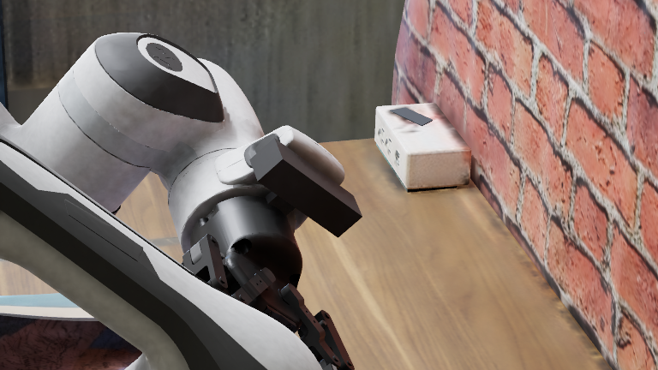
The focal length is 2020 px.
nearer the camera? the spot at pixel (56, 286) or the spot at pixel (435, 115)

the spot at pixel (56, 286)

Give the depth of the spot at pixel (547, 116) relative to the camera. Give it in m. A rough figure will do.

2.0m

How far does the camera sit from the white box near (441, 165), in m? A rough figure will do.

2.2m

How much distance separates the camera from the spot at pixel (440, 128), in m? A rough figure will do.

2.2m

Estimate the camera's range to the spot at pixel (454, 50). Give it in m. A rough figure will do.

2.3m

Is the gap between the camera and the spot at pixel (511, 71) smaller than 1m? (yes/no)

no

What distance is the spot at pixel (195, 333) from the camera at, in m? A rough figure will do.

1.0m

